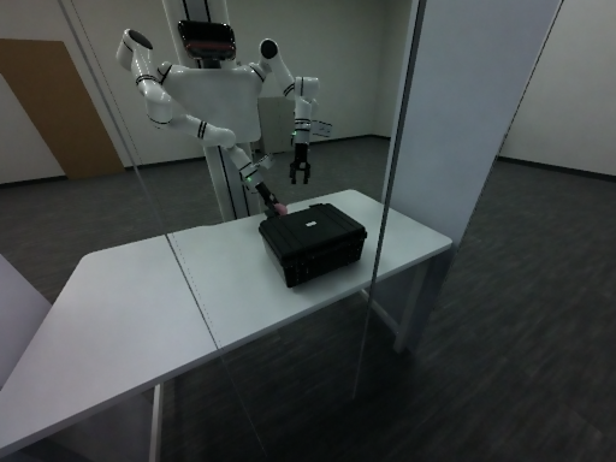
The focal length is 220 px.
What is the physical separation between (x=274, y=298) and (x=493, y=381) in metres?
1.212

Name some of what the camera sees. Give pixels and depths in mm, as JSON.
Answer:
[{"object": "black box", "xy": [306, 252], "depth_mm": 546}]

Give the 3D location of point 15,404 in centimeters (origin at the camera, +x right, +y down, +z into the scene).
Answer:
(-53.3, 31.6, 39.3)

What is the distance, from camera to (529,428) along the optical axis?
89.1cm

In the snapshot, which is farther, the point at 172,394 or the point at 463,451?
the point at 172,394

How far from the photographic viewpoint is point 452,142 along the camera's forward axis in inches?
27.57

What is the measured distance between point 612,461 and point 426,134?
55.22 inches

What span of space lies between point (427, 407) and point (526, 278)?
1.314 metres

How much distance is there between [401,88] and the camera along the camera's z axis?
32.23 inches

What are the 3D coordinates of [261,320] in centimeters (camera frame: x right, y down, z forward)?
(-11.2, 21.7, 52.3)

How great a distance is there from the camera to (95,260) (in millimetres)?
748

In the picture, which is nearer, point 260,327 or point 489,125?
point 260,327

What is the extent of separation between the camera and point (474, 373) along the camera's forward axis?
1071 mm

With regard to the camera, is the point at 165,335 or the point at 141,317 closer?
the point at 165,335

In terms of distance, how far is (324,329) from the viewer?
4.278ft

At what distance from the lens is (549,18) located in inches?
18.14

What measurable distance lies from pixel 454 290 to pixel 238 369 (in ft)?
4.835

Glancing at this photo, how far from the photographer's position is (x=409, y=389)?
102.5 cm
